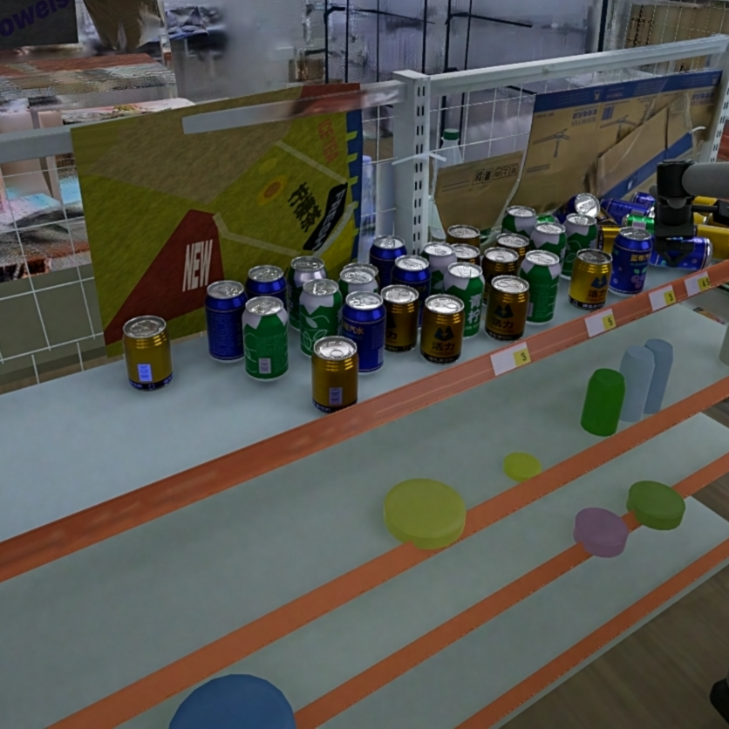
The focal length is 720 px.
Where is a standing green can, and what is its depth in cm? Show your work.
Position in the image: (270, 331)
Edge pixels: (264, 296), (266, 380)
Apparent span = √((266 − 264)² + (380 − 296)²) = 84 px
Physical span ≈ 12.4 cm
Distance = focal length × physical span / apparent span = 720 × 12.4 / 84 = 106.3 cm
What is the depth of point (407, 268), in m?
1.164
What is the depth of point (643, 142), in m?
1.604
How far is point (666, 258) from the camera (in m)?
1.388
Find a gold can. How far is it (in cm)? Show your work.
Position in the image: (585, 295)
Edge pixels: (585, 310), (595, 249)
Apparent span = √((595 − 585)² + (310 − 249)²) = 62 px
Physical span ≈ 11.0 cm
Distance = focal length × physical span / apparent span = 720 × 11.0 / 62 = 127.7 cm
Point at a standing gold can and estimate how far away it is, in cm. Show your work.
Position in the image: (327, 392)
Edge pixels: (311, 375), (358, 375)
Apparent span = 358 − 311 = 47 px
Physical span ≈ 6.4 cm
Distance = focal length × physical span / apparent span = 720 × 6.4 / 47 = 98.0 cm
